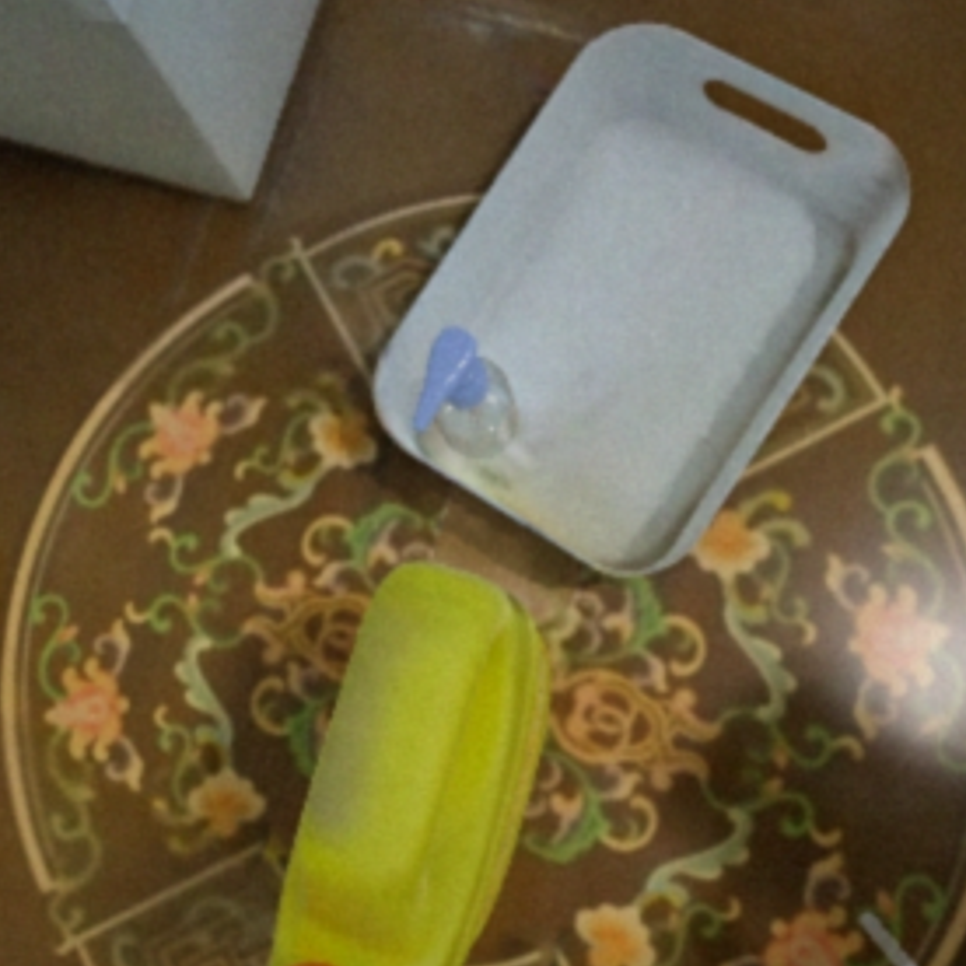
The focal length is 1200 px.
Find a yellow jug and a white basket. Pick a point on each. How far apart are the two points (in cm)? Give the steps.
Yellow jug: at (432, 715), depth: about 29.8 cm
White basket: at (621, 327), depth: about 53.7 cm
Gap in the image plane: about 16.5 cm
Depth gap = 53.7 - 29.8 = 23.9 cm
Straight-line distance = sqrt(gap in the image plane^2 + depth gap^2) = sqrt(16.5^2 + 23.9^2) = 29.0 cm
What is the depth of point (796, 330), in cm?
52.4
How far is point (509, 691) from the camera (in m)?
0.35
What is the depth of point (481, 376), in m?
0.46
